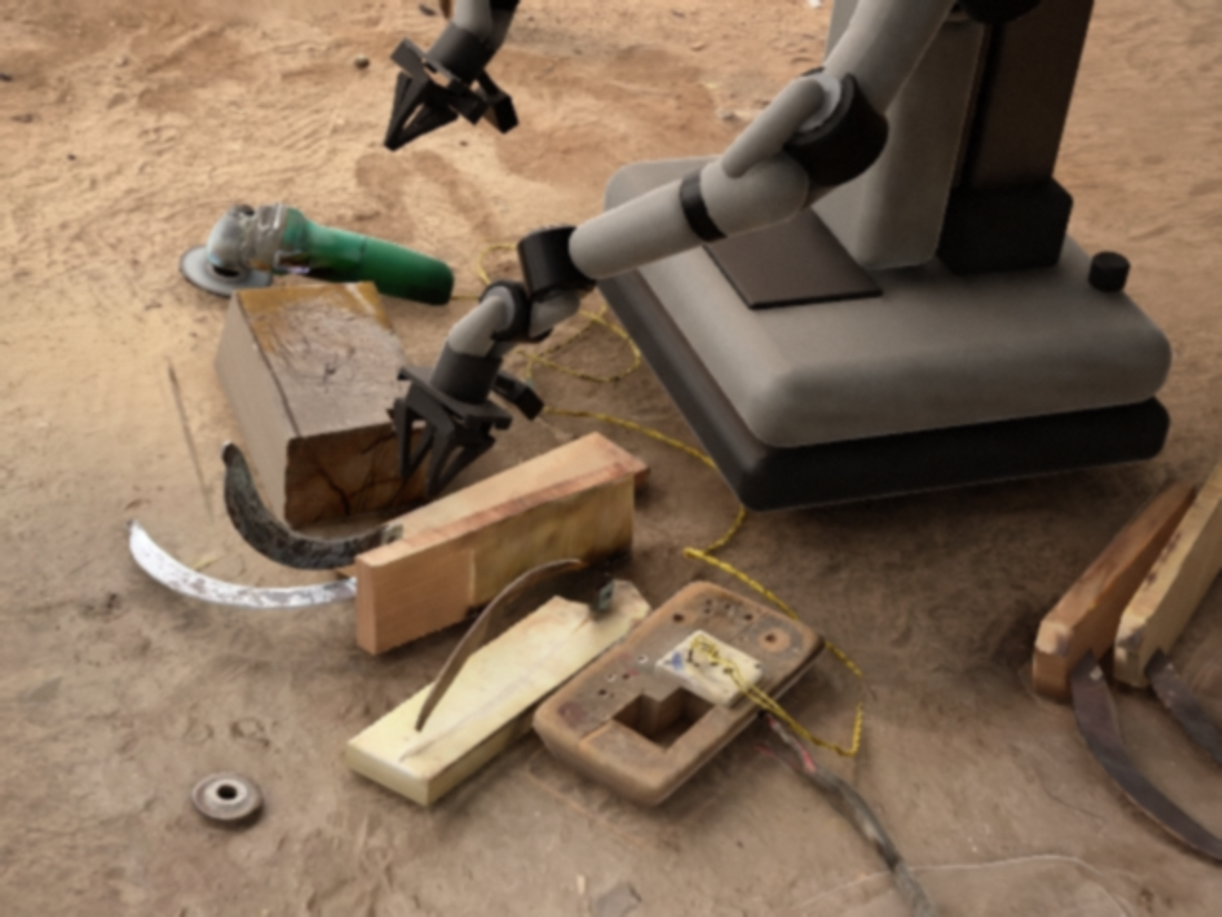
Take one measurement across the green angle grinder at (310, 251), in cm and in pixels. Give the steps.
Actual span ≈ 27.5 cm
Endpoints: (191, 248), (431, 256)
Span in the image = √((431 - 191)² + (256 - 248)²) = 240 px
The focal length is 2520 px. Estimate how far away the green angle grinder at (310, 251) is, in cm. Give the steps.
Distance = focal length · actual span / span in the image = 2520 · 27.5 / 240 = 288.8 cm
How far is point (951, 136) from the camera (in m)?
2.50
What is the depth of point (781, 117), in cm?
214.2
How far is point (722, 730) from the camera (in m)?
2.23
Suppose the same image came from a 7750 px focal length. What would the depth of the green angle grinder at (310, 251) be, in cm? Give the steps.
Distance = focal length · actual span / span in the image = 7750 · 27.5 / 240 = 888.0 cm
